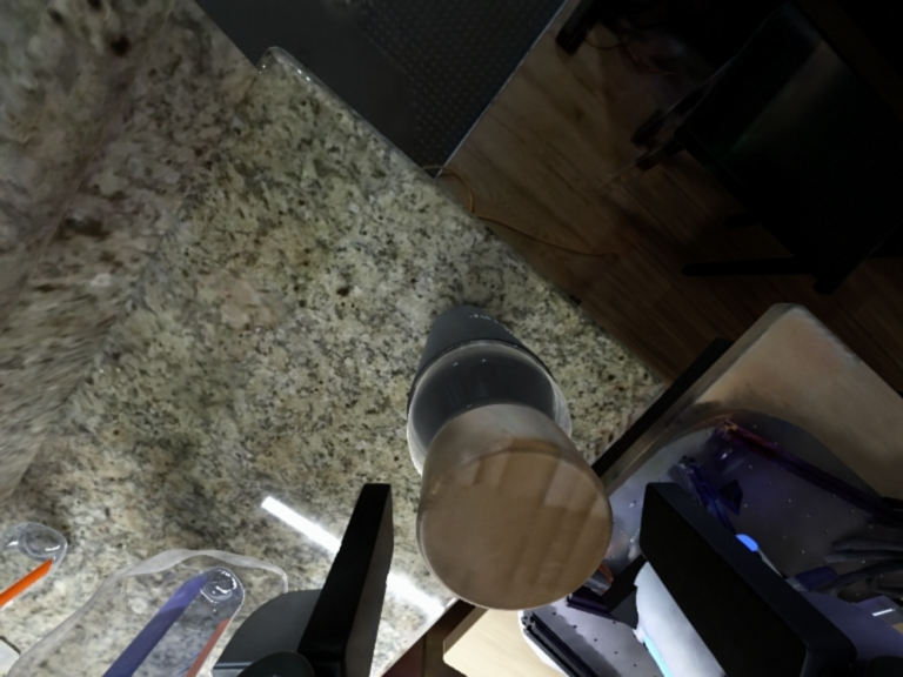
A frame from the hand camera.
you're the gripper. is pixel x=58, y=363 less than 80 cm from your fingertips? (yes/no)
yes

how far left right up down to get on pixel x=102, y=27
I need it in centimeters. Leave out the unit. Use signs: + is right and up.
[-19.9, 19.0]

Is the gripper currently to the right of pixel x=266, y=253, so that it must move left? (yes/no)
yes

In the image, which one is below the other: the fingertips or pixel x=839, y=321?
the fingertips

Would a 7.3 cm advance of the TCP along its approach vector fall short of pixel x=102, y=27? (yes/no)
yes

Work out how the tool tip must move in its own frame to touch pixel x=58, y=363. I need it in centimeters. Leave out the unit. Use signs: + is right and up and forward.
[-37.4, -1.2, 18.3]

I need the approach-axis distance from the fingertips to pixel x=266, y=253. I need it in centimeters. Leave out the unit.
21.2

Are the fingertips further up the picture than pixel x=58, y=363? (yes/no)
no

